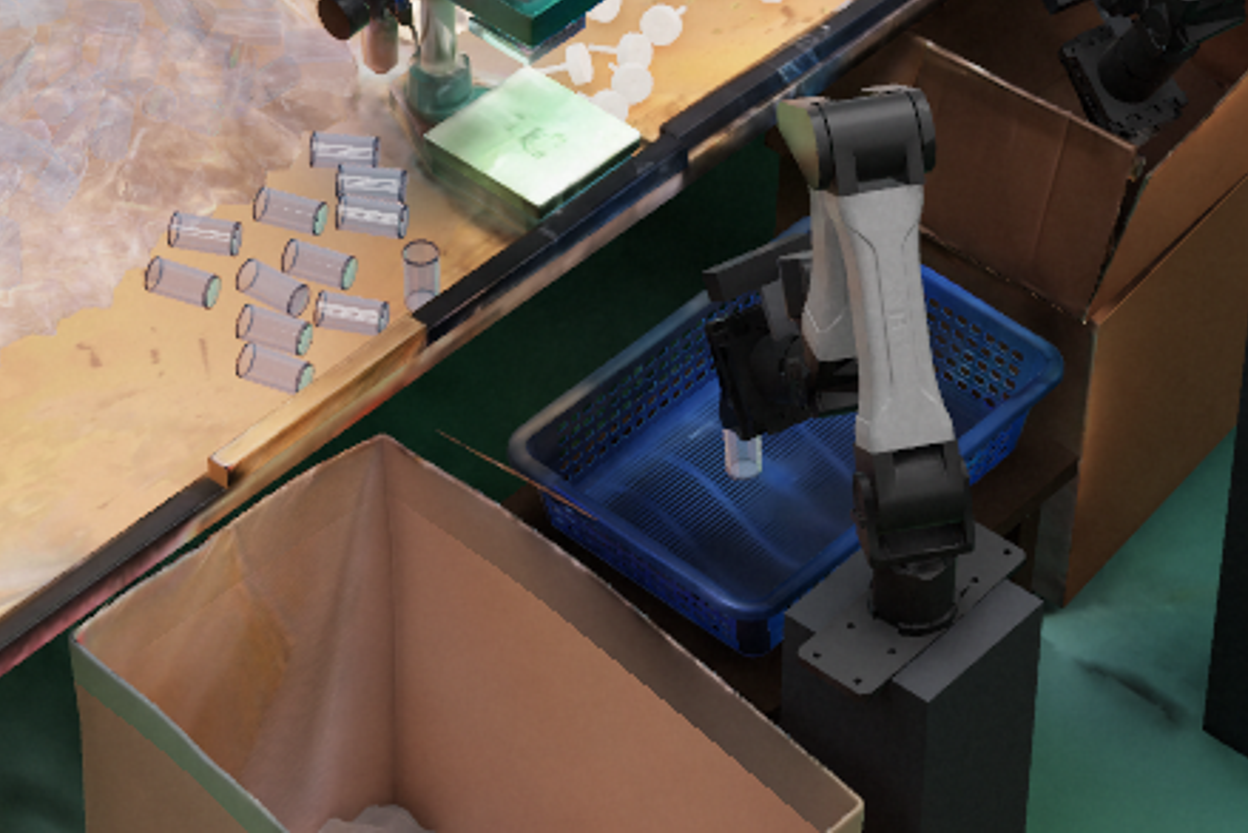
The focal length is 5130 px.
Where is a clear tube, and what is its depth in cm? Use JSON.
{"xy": [368, 211], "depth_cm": 418.6}
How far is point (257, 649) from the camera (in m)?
4.144
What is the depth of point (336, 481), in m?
4.104
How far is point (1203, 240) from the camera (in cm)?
460.6
